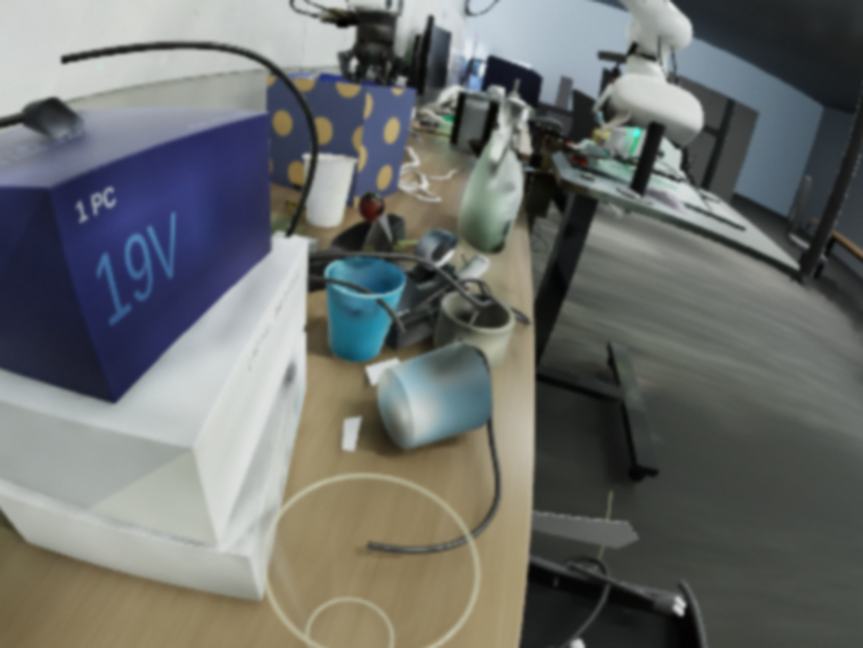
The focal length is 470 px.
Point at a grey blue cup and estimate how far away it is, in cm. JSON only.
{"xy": [424, 390], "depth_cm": 35.3}
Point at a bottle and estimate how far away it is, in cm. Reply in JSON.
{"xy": [498, 169], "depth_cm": 69.3}
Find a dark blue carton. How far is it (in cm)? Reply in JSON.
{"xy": [134, 211], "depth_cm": 17.5}
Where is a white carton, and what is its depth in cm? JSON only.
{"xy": [154, 432], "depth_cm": 18.3}
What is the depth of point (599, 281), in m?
2.231
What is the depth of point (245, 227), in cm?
28.3
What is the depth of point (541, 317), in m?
1.215
